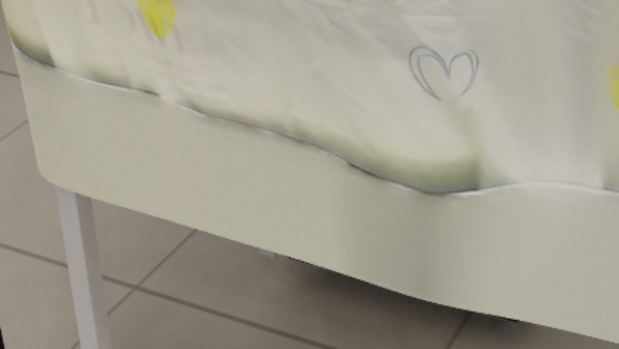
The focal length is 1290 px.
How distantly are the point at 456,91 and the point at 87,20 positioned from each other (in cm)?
50.5

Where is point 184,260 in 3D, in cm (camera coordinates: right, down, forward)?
(-24.4, 16.8, 253.3)

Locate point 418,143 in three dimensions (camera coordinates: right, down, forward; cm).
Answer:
(12.2, -3.5, 143.9)

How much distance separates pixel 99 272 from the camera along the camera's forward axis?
198.0 centimetres

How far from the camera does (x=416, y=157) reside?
4.771 feet

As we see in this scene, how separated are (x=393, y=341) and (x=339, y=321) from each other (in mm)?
113

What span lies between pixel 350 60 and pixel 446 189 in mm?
187

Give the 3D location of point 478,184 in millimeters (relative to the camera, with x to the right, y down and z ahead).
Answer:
(191, 12, 1454)

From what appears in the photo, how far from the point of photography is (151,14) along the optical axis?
154.8cm

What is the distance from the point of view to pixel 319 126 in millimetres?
1515

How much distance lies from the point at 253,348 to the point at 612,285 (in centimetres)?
96.2

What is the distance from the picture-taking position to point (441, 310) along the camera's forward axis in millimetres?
2374

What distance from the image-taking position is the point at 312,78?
1476 mm

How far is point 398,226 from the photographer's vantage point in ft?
5.039

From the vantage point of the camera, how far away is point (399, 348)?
228.7 centimetres

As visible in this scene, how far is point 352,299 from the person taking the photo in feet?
7.910

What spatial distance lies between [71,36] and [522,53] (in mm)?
608
